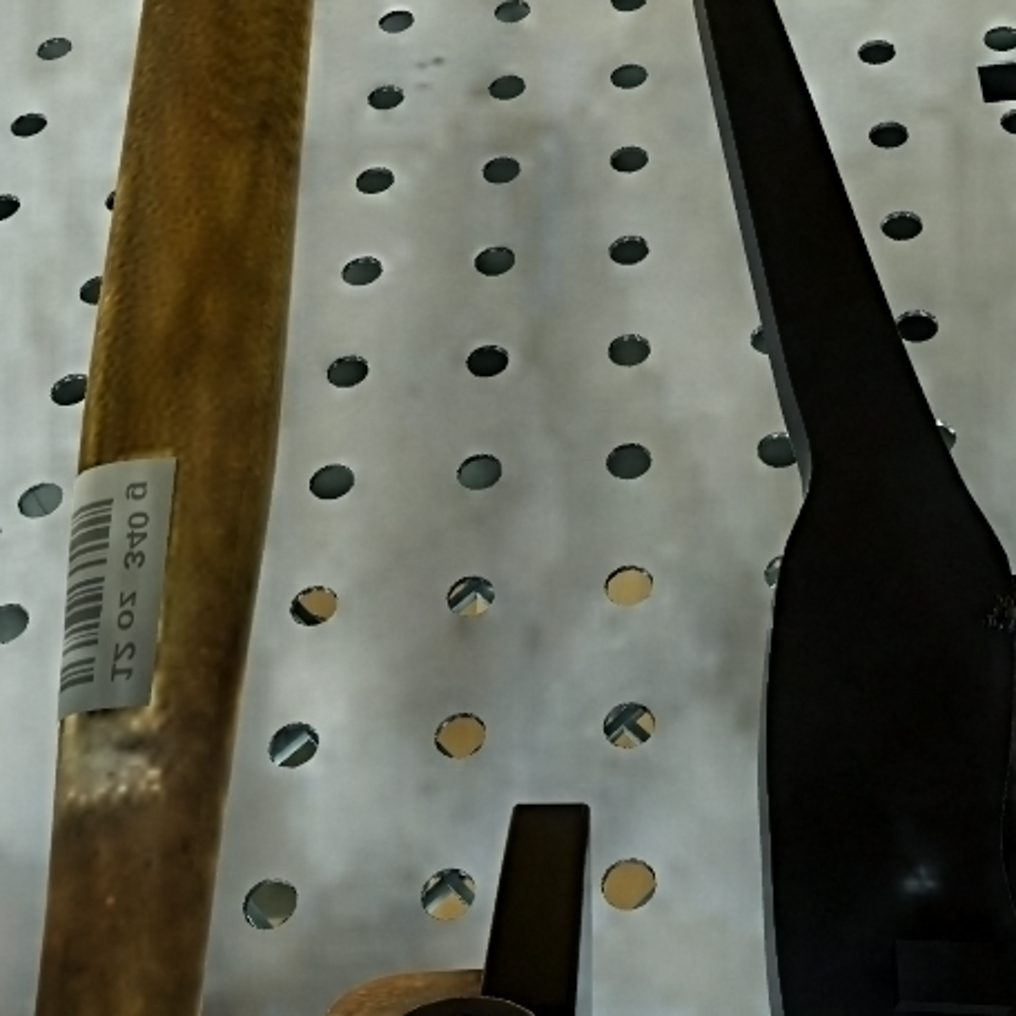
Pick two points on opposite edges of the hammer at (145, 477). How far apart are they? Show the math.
True span ≈ 2.5 cm
Opposite edges: (77, 469), (271, 493)
Span in pixels = √((271 − 77)² + (493 − 469)²) = 195 px
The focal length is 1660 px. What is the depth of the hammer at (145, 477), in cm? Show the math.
Distance = focal length × true span / span in pixels = 1660 × 2.5 / 195 = 21.3 cm
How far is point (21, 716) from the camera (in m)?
0.256
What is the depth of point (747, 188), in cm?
23.3
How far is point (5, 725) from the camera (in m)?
0.256
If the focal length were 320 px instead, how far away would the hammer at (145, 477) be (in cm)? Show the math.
Distance = focal length × true span / span in pixels = 320 × 2.5 / 195 = 4.1 cm
